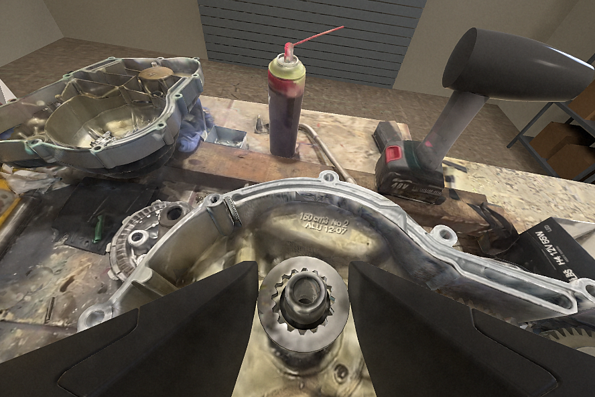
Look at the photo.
Query: how far forward must the claw go to be level with the gear located at (566, 337)
Tell me briefly.
Result: Approximately 30 mm.
Query: Determine if the end effector, advanced 200 mm along its pointing direction, would still be short of the small grey tray located at (230, 133). (yes/no)
Result: Yes.
Query: For pointing straight at the small grey tray located at (230, 133), is the needed shift up or down in the camera frame? Answer in a sentence.
Result: Go up.
Query: Work out how far left or right the dark grey flat plate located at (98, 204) is from the claw. Tell me briefly.
Result: 290 mm left, roughly.
Query: how far ahead of the gripper tips is the dark grey flat plate along its axis
Tell me briefly.
Result: Looks like 264 mm.
Query: Lining up with the gear located at (566, 337) — what's the left/right and up/down move for the gripper? Answer in a sentence.
Result: Translate 127 mm right and 46 mm down.
Query: In the wrist view, how should the gripper be shifted to sit in line with the silver engine side cover located at (25, 137)? Tell me briefly.
Result: Approximately 356 mm left and 67 mm up.
Query: For alignment with the small grey tray located at (230, 133), what lateral step should the arm take? Answer in a sentence.
Result: I'd say 127 mm left.
